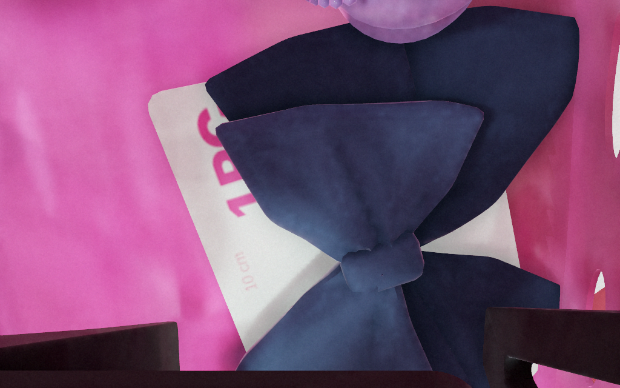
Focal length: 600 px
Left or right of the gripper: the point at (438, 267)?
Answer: Right.
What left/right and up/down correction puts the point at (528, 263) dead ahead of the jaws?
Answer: 51 mm right, then 13 mm up.
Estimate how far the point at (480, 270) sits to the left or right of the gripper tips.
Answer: 36 mm right.
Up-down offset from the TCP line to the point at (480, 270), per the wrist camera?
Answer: 14 mm up.
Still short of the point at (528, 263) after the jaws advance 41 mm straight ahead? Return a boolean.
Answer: False
